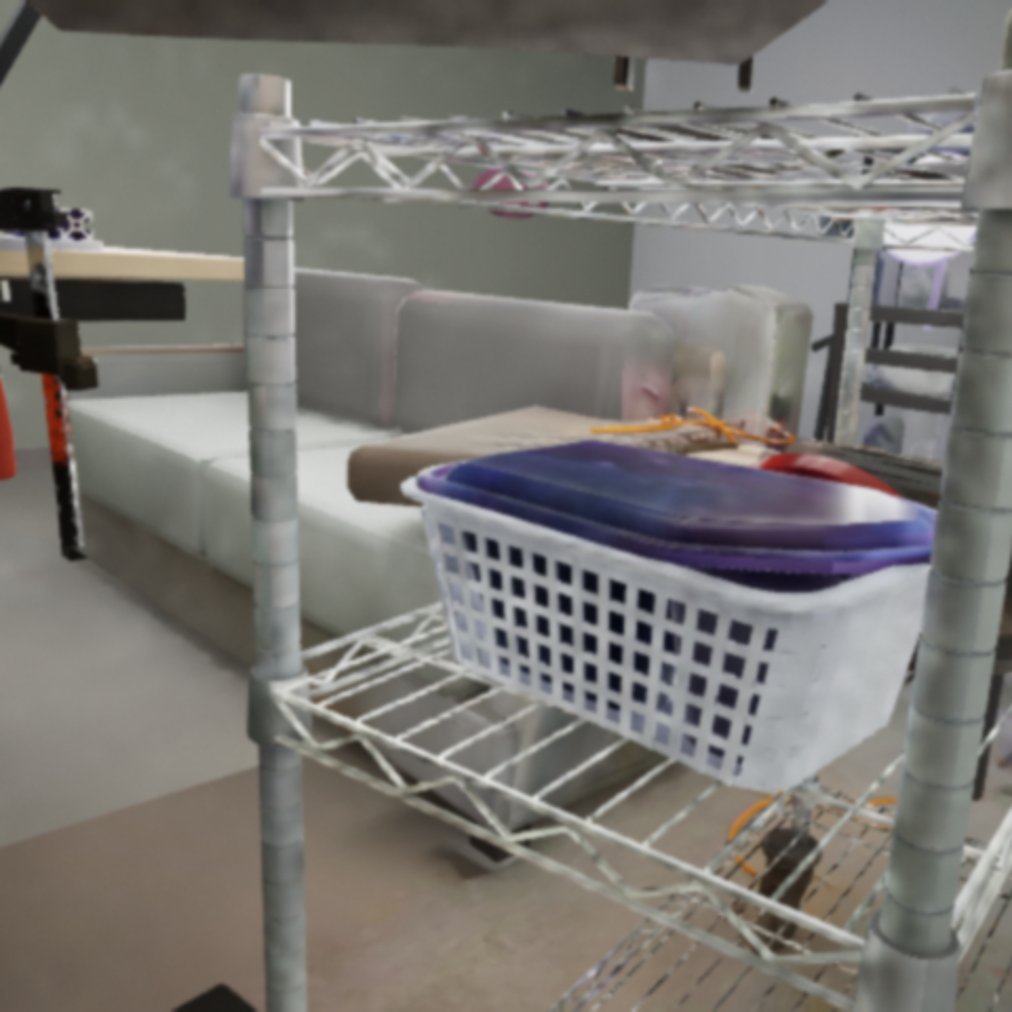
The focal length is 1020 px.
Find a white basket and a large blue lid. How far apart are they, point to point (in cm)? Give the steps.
White basket: pixel (846, 692), depth ≈ 49.3 cm
Large blue lid: pixel (555, 496), depth ≈ 53.7 cm
Gap in the image plane ≈ 17.0 cm
Depth gap = 53.7 - 49.3 = 4.4 cm
Distance = √(gap in the image plane² + depth gap²) = √(17.0² + 4.4²) = 17.6 cm
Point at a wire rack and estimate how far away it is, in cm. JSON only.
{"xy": [1004, 165], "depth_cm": 31.1}
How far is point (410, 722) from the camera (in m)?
1.736
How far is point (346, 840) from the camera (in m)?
1.646
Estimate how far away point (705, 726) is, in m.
0.486
